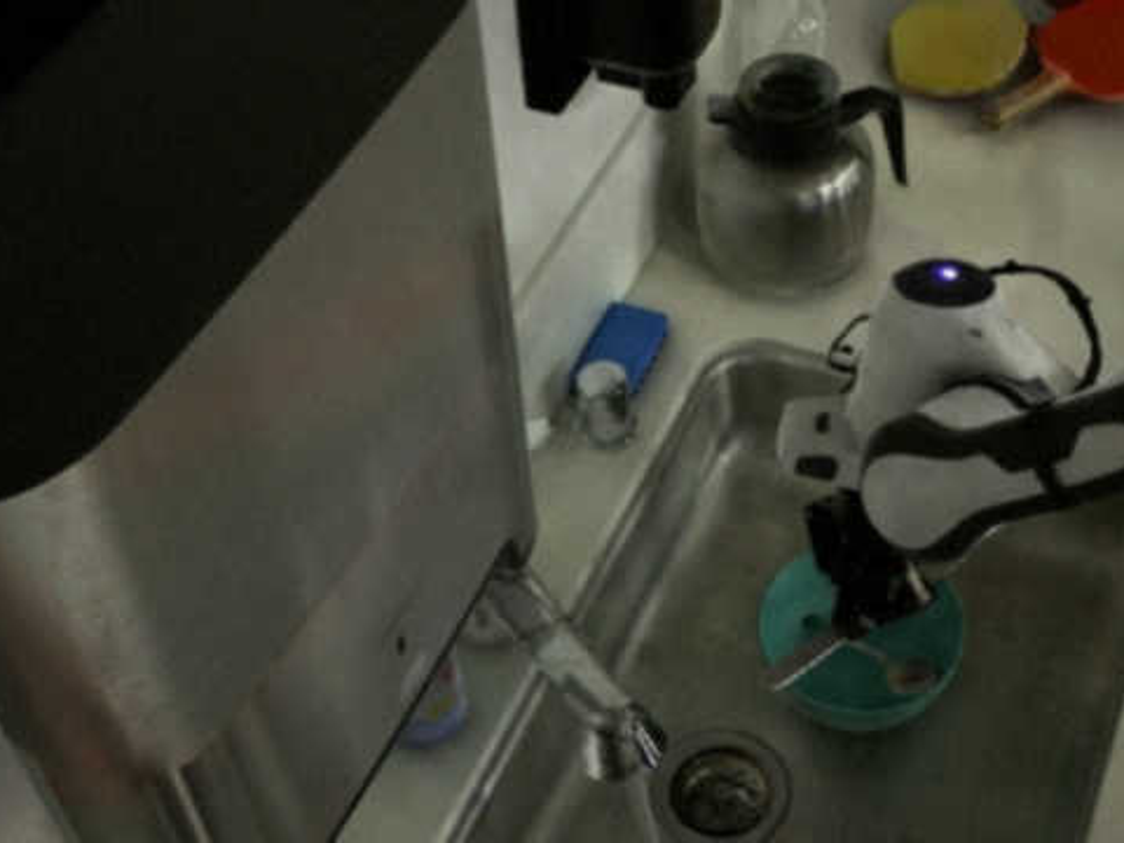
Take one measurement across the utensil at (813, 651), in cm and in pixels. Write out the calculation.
Physical span ≈ 8.7 cm
Opposite edges: (759, 686), (847, 631)
Apparent span = √((847 - 759)² + (686 - 631)²) = 104 px
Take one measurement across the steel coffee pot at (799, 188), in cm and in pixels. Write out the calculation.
Physical span ≈ 19.7 cm
Opposite edges: (695, 195), (910, 188)
Apparent span = √((910 - 695)² + (195 - 188)²) = 215 px
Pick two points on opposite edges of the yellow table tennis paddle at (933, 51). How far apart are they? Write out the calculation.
Physical span ≈ 14.7 cm
Opposite edges: (882, 51), (1022, 51)
Apparent span = 1022 - 882 = 140 px
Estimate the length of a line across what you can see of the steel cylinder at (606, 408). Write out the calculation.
Physical span ≈ 8.0 cm
Opposite edges: (606, 360), (606, 453)
Apparent span = 453 - 360 = 93 px
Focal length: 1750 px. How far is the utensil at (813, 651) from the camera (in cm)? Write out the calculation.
Depth = focal length × physical span / apparent span = 1750 × 8.7 / 104 = 146.4 cm
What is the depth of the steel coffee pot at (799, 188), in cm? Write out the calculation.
Depth = focal length × physical span / apparent span = 1750 × 19.7 / 215 = 160.3 cm
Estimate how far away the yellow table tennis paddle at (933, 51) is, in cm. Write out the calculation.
Depth = focal length × physical span / apparent span = 1750 × 14.7 / 140 = 183.8 cm
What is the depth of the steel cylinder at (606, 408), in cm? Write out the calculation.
Depth = focal length × physical span / apparent span = 1750 × 8.0 / 93 = 150.5 cm
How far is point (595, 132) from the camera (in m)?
1.48
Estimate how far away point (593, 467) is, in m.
1.48
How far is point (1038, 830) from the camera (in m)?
1.39
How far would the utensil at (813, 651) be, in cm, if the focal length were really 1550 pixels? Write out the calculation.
Depth = focal length × physical span / apparent span = 1550 × 8.7 / 104 = 129.7 cm
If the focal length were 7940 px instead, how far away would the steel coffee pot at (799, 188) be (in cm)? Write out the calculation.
Depth = focal length × physical span / apparent span = 7940 × 19.7 / 215 = 727.5 cm
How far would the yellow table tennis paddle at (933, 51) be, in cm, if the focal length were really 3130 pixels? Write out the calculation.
Depth = focal length × physical span / apparent span = 3130 × 14.7 / 140 = 328.6 cm
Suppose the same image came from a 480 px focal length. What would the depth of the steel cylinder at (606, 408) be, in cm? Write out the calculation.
Depth = focal length × physical span / apparent span = 480 × 8.0 / 93 = 41.3 cm
